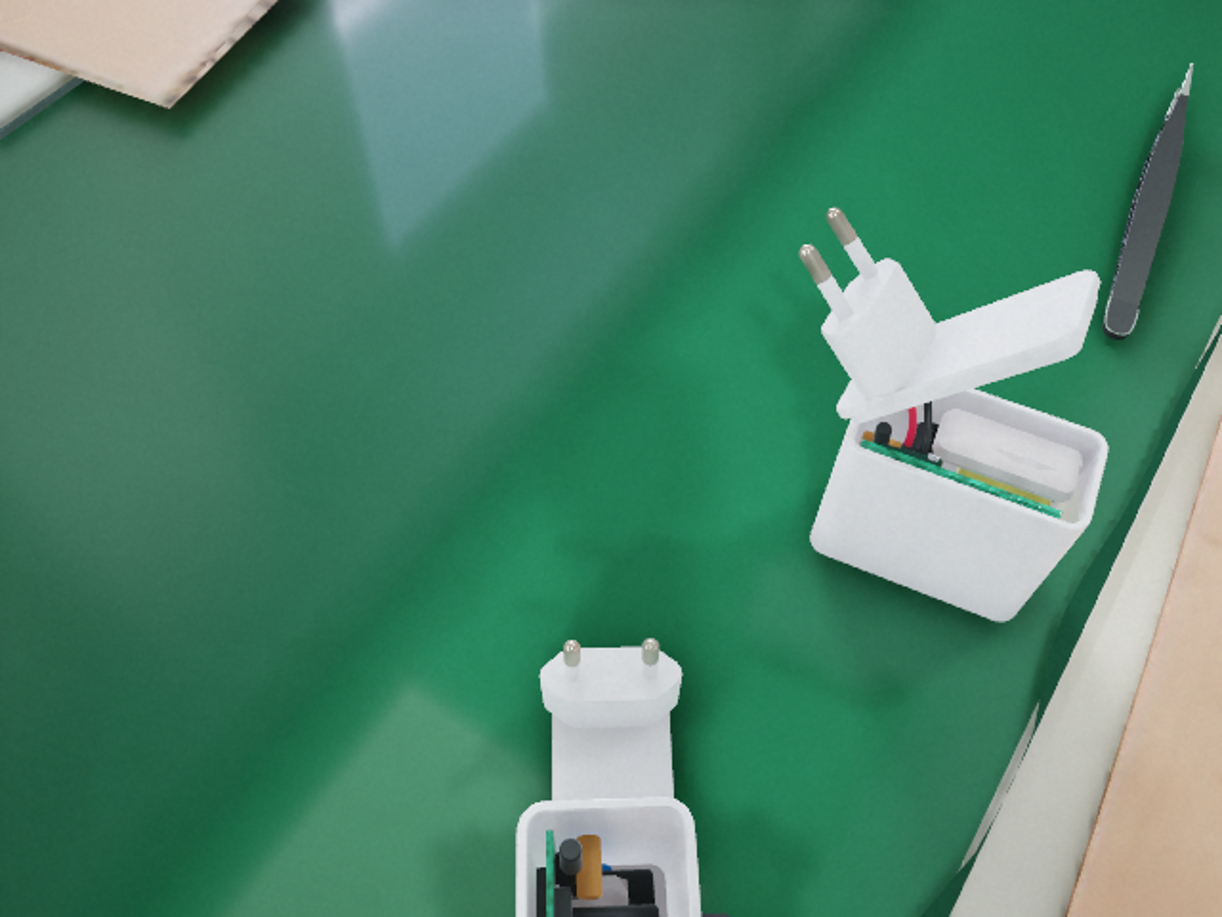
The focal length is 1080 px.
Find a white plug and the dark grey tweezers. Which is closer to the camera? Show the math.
White plug: at (592, 717), depth: about 26.7 cm
Dark grey tweezers: at (1169, 140), depth: about 38.1 cm
Compare the depths: 26.7 < 38.1
Closer: white plug
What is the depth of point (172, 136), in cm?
39.5
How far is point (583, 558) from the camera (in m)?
0.31
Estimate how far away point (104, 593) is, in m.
0.30
